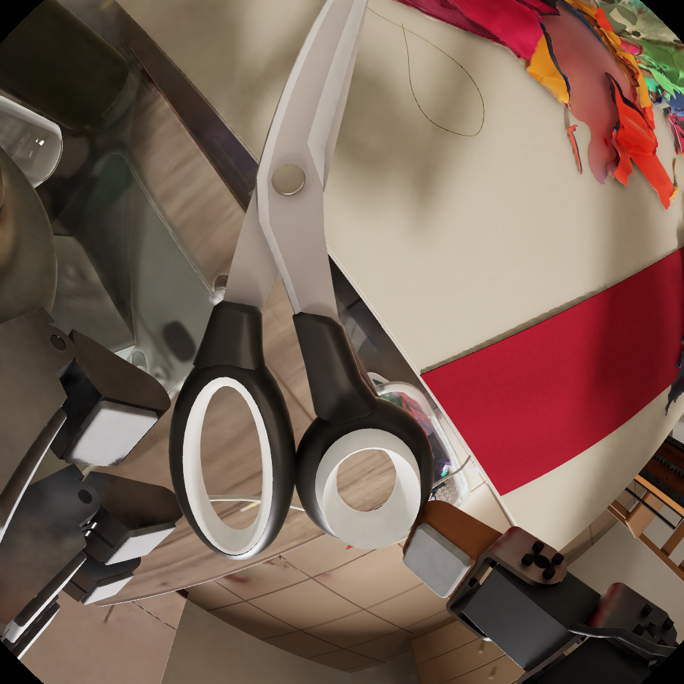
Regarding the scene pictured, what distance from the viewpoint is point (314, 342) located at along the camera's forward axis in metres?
0.079

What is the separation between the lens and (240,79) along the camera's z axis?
0.120 metres

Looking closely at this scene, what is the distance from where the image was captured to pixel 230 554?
92 millimetres

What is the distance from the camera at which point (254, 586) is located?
4.063ft

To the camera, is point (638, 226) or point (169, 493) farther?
point (638, 226)

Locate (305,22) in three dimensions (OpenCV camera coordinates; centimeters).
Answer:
(-2.1, -18.6, 11.3)

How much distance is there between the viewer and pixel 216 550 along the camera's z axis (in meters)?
0.091

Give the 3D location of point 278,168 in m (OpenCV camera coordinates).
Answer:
(-0.016, -0.044, 0.069)

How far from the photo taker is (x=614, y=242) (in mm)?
154

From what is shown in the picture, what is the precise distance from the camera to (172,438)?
0.081 meters

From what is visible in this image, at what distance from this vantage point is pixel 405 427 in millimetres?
86

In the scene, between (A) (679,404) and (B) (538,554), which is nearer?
(B) (538,554)

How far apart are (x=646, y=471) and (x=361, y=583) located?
54.98 inches

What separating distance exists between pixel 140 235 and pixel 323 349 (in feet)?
0.607

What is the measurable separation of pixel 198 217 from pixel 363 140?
4.63 inches

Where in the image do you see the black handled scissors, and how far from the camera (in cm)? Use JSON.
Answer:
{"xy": [329, 57], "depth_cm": 6.5}

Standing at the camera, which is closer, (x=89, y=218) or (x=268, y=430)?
(x=268, y=430)

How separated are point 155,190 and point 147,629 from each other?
128.6 centimetres
